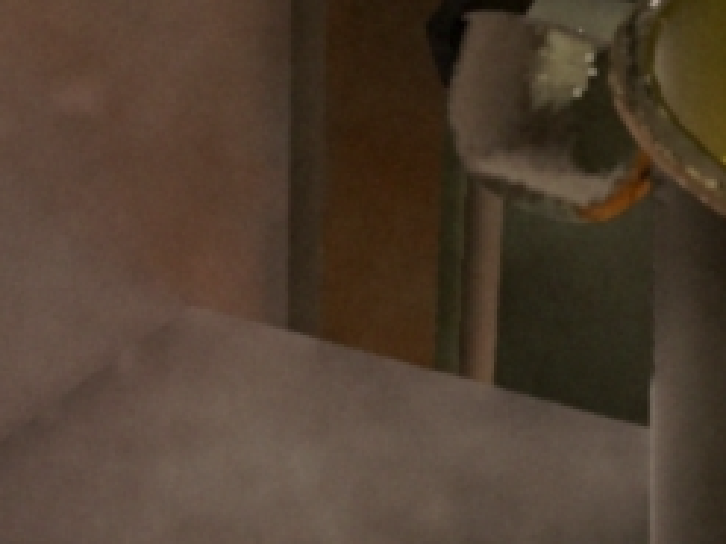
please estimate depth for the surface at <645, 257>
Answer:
137.5 centimetres.
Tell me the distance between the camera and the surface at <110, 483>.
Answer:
56.4 centimetres.
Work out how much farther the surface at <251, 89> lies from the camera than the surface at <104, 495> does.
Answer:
8.8 centimetres.
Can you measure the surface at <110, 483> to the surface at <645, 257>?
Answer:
83.7 centimetres.
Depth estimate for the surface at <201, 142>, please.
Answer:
63.1 centimetres.
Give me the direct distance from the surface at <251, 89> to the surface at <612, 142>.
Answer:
11.9 centimetres.
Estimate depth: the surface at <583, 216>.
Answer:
57.7 centimetres.
